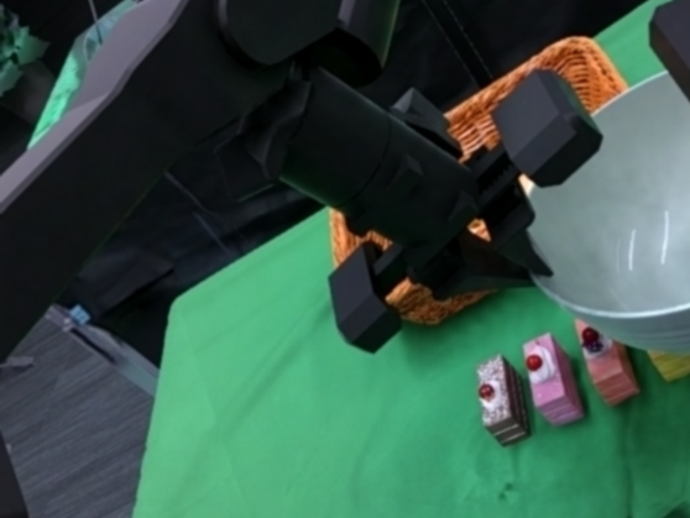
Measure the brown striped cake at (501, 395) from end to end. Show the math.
Actual size ≈ 7.1 cm
Opposite edges: (495, 356), (510, 446)
Apparent size = √((510 − 495)² + (446 − 356)²) = 91 px
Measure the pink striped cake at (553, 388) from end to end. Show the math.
Actual size ≈ 6.9 cm
Opposite edges: (540, 337), (563, 423)
Apparent size = √((563 − 540)² + (423 − 337)²) = 89 px
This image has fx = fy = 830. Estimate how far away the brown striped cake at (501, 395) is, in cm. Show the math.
Depth = focal length × actual size / apparent size = 830 × 7.1 / 91 = 64.8 cm
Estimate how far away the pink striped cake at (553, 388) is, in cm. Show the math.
Depth = focal length × actual size / apparent size = 830 × 6.9 / 89 = 64.3 cm
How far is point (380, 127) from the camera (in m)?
0.408
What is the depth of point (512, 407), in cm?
62.5
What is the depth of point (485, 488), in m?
0.631
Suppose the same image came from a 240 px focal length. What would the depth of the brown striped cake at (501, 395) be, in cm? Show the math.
Depth = focal length × actual size / apparent size = 240 × 7.1 / 91 = 18.7 cm
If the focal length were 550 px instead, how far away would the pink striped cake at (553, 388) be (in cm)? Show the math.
Depth = focal length × actual size / apparent size = 550 × 6.9 / 89 = 42.6 cm
